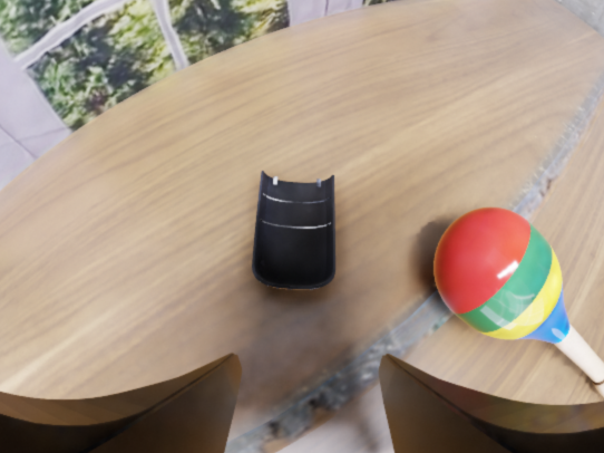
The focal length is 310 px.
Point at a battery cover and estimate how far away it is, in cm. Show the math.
Location: (283, 233)
Edges: (255, 228), (335, 234)
Apparent size = √((335 - 255)² + (234 - 228)²) = 80 px
Real size ≈ 4.1 cm
Distance from the camera = focal length · real size / apparent size = 310 · 4.1 / 80 = 15.9 cm
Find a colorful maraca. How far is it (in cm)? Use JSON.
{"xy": [519, 296], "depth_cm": 10.2}
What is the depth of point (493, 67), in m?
0.260
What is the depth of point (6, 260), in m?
0.150
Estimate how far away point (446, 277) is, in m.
0.123
